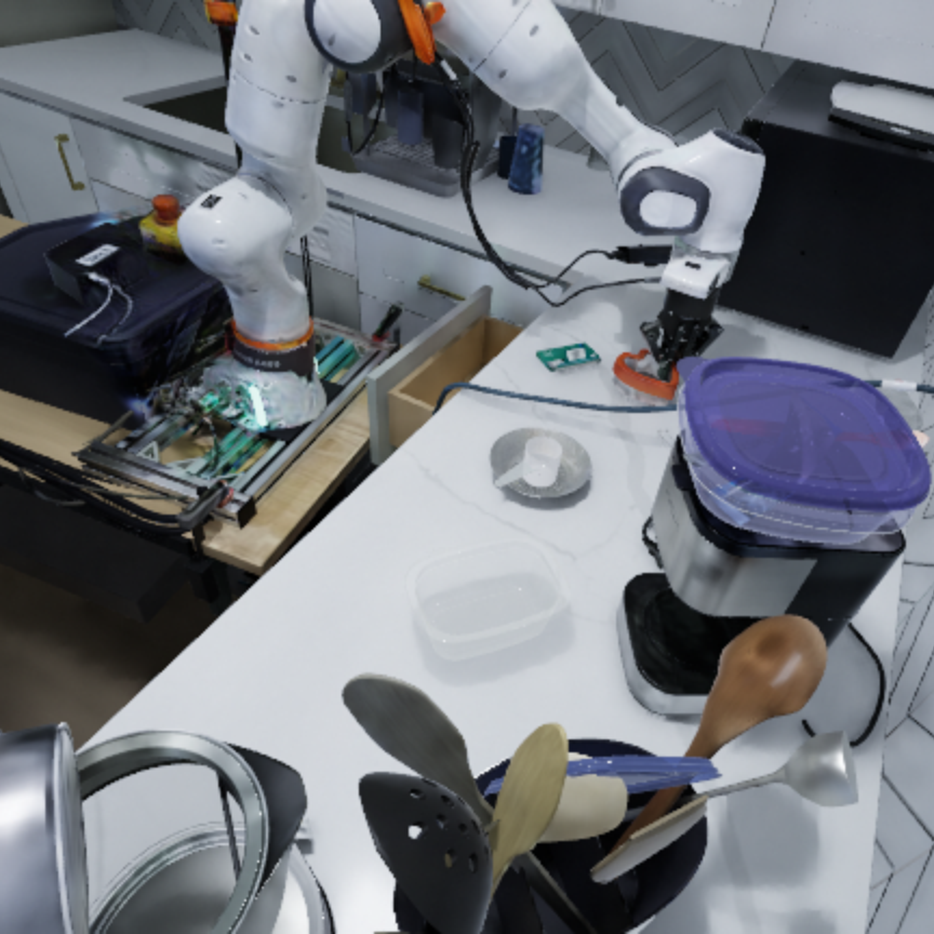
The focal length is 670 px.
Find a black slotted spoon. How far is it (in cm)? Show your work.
Position in the image: (407, 798)
Edges: (385, 771), (484, 919)
Span in the image = sqrt((484 - 385)**2 + (919 - 771)**2) = 178 px
True span ~ 6.5 cm
Depth = focal length * true span / span in the image = 670 * 6.5 / 178 = 24.5 cm
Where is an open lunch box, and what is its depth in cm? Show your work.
Position in the image: (515, 602)
Edges: (415, 617), (561, 568)
Span in the image = sqrt((561 - 415)**2 + (617 - 568)**2) = 154 px
True span ~ 15.7 cm
Depth = focal length * true span / span in the image = 670 * 15.7 / 154 = 68.3 cm
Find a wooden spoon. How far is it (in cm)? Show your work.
Position in the image: (781, 669)
Edges: (726, 645), (766, 719)
Span in the image = sqrt((766 - 726)**2 + (719 - 645)**2) = 84 px
True span ~ 5.8 cm
Depth = focal length * true span / span in the image = 670 * 5.8 / 84 = 46.3 cm
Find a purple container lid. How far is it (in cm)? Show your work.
Position in the image: (738, 411)
Edges: (688, 419), (922, 448)
Span in the image = sqrt((922 - 688)**2 + (448 - 419)**2) = 236 px
True span ~ 17.1 cm
Depth = focal length * true span / span in the image = 670 * 17.1 / 236 = 48.5 cm
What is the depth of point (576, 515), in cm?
83.8
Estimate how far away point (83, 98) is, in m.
1.735
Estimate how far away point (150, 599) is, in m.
1.488
